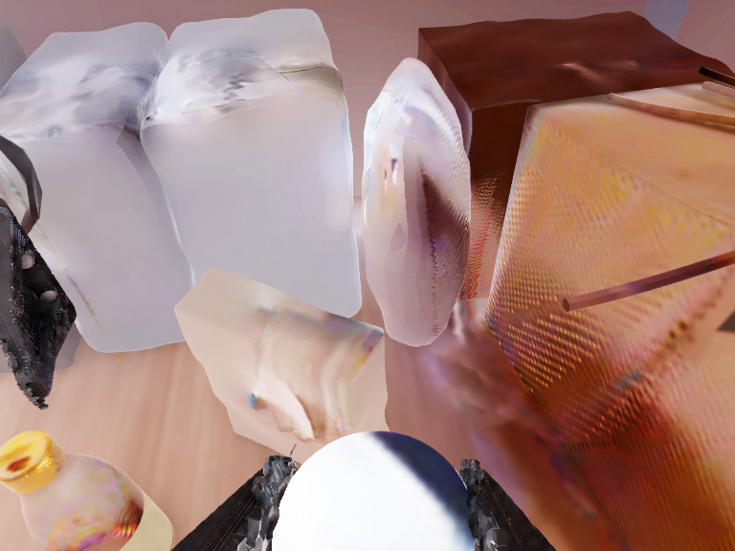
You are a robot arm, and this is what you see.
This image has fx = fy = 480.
* **3D dist the beige carton at pixel 281,345 to the spot at pixel 276,427:** 4.9 inches
* **range the spot at pixel 150,59 to the spot at pixel 601,294:** 20.1 inches
* **the beige carton at pixel 281,345 camera distance:** 13.1 inches
